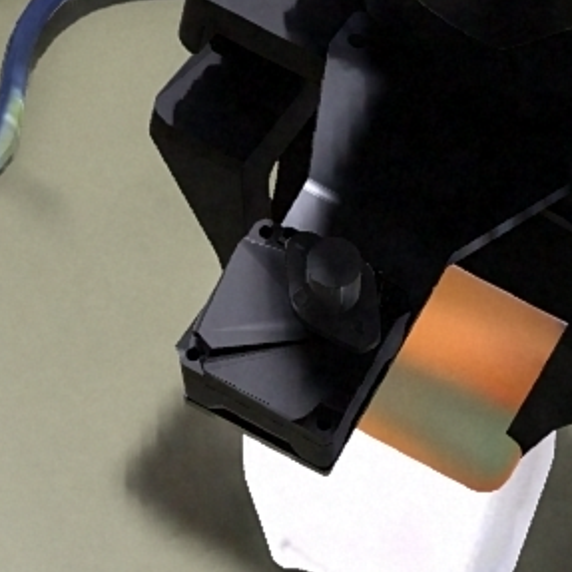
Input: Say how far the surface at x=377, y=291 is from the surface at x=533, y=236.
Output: 0.065 meters
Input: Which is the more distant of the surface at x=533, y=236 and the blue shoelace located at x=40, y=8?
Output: The blue shoelace located at x=40, y=8
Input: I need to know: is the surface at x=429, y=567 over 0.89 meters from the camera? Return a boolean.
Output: False
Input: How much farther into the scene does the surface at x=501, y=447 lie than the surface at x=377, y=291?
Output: 0.116 meters
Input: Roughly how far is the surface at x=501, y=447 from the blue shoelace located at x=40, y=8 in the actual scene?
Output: 0.164 meters
